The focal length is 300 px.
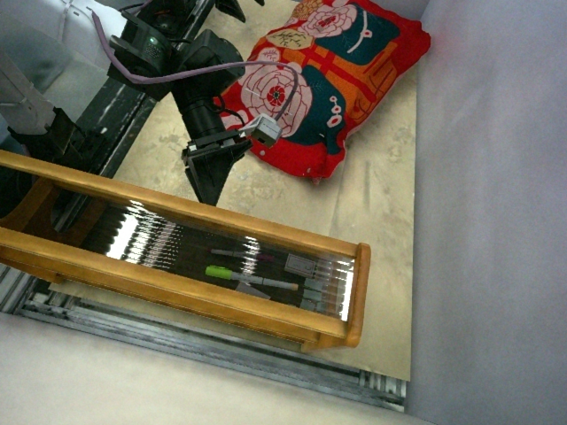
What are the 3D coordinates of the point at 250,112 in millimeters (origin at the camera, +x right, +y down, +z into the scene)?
(-85, -256, 763)

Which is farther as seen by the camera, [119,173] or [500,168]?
[119,173]

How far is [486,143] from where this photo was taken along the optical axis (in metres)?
0.499

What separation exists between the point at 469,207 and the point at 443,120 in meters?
0.272

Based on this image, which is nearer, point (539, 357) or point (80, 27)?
point (539, 357)

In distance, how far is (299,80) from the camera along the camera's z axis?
73.6 centimetres

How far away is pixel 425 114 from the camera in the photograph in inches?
31.27

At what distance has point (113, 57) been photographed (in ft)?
1.140

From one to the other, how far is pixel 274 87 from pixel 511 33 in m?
0.476

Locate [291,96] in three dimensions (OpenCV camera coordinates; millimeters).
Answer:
(14, -198, 505)

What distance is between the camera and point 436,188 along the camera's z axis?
2.089ft

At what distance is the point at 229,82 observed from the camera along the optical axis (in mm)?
418

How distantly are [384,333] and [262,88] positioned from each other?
2.063ft

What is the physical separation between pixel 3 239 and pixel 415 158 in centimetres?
81.6

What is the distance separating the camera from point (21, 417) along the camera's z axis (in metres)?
0.075

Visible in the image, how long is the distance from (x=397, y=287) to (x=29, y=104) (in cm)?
74.1

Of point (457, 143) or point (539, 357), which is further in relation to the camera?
point (457, 143)

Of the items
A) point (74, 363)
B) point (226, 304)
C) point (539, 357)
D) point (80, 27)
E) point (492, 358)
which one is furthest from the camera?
point (492, 358)

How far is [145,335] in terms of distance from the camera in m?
0.563

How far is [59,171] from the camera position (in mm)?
342

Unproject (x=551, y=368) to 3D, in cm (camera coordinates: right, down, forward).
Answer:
(27.3, 15.9, 30.2)

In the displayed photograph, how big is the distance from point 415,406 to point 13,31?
135.8 centimetres

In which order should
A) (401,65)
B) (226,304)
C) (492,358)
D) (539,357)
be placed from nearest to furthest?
(226,304)
(539,357)
(492,358)
(401,65)
